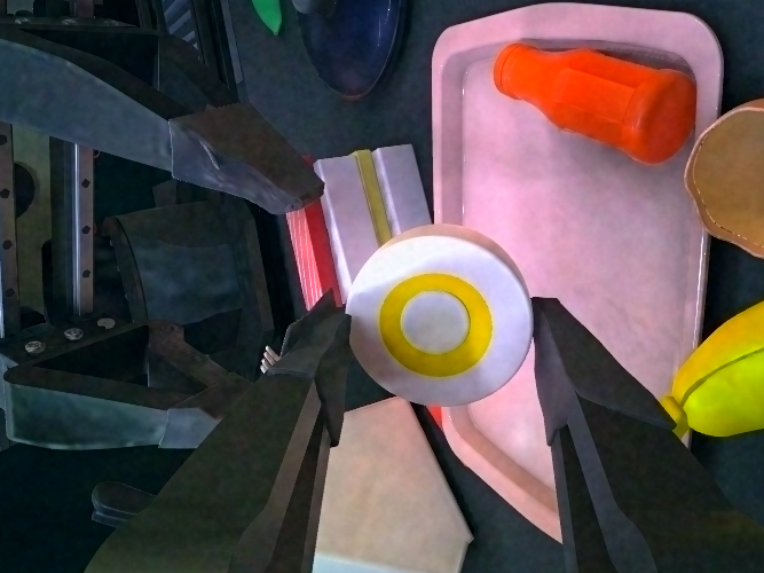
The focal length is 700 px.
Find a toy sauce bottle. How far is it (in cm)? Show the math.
Location: (621, 108)
Edge pixels: (584, 135), (604, 55)
Span in the image = sqrt((604 - 584)**2 + (135 - 55)**2) = 82 px
Real span ~ 2.6 cm
Depth = focal length * real span / span in the image = 700 * 2.6 / 82 = 22.2 cm
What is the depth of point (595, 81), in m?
0.22
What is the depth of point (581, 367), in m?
0.13
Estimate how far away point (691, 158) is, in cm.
19.0
